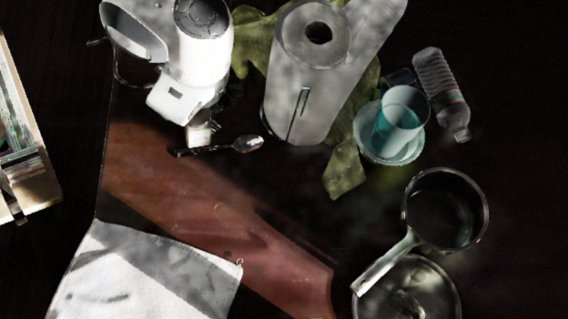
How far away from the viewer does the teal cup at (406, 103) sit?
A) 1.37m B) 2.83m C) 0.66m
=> A)
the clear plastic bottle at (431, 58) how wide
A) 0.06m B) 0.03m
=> A)
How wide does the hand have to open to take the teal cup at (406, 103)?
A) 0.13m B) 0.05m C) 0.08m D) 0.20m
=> C)
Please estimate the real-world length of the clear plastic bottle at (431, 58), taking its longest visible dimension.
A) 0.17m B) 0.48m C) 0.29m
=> A)
